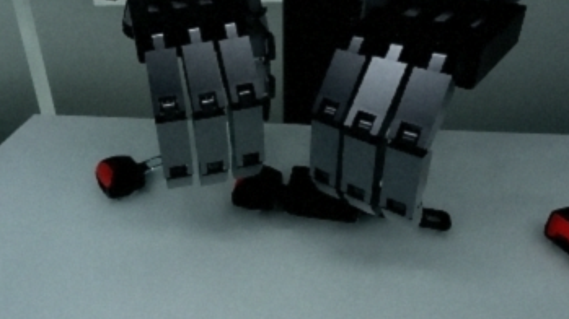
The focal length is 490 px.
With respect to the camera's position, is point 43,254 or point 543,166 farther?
point 543,166

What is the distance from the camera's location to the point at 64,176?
0.58m

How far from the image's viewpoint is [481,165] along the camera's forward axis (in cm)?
61.5

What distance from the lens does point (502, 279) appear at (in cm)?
46.7

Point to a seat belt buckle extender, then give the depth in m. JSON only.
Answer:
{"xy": [119, 171], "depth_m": 0.536}

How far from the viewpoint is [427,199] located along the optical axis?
558 mm

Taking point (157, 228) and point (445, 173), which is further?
point (445, 173)

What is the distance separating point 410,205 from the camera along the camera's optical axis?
397 mm

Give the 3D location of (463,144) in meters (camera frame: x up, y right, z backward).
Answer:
(0.023, 0.215, -0.655)

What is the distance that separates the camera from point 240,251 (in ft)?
1.58

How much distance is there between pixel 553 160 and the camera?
0.63 metres

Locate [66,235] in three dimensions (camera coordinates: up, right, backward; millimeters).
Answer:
(-79, -227, -492)

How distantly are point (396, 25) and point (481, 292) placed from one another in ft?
0.76

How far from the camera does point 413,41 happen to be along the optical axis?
38.0cm

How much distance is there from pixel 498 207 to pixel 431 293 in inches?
5.94

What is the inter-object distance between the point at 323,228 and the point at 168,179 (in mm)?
169

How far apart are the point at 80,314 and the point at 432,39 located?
359 mm

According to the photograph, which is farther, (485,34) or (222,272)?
(222,272)
